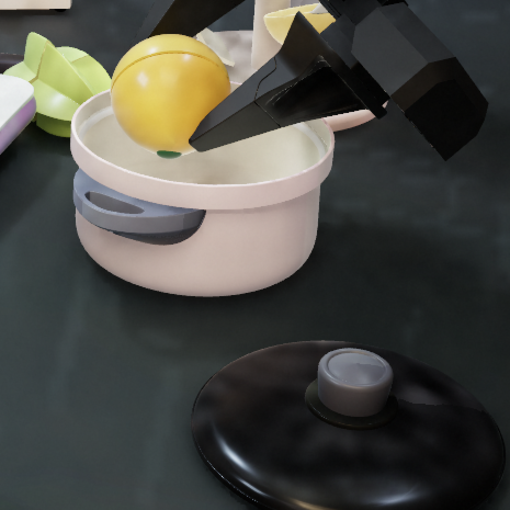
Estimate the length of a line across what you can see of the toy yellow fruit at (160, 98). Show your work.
True size ≈ 5.0 cm
Endpoints: (134, 142), (197, 40)
Apparent size = √((197 - 134)² + (142 - 40)²) = 120 px
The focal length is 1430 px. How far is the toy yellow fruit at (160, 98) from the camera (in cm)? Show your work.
Distance from the camera = focal length · true size / apparent size = 1430 · 5.0 / 120 = 59.6 cm
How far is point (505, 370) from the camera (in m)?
0.569
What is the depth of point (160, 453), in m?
0.511
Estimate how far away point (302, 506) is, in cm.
47.6
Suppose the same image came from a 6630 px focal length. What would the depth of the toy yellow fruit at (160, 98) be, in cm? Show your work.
Distance from the camera = focal length · true size / apparent size = 6630 · 5.0 / 120 = 276.2 cm
